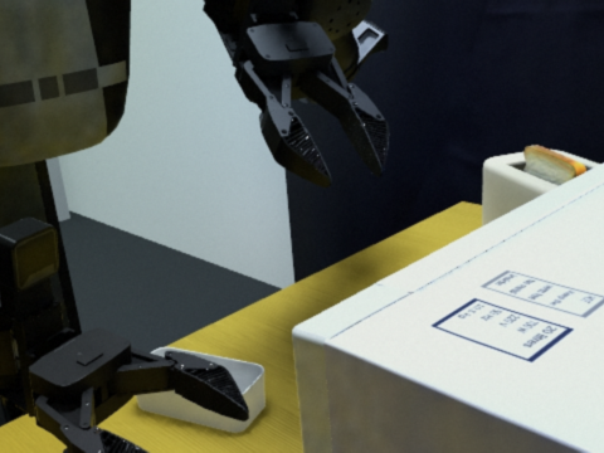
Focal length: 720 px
How far does the camera sit from the spot at (555, 184)? Measure in meters. Answer in a sentence.
Measured from the camera, the spot at (555, 184) is 0.943 meters away.
What's the range from the camera to the spot at (193, 407)? Measure in meters. Answer in a sentence.
The spot at (193, 407) sits 0.770 meters from the camera.
What's the depth of the spot at (548, 239) in this frame? Measure in meters. Answer in a sentence.
Judging by eye, the spot at (548, 239) is 0.537 meters from the camera.
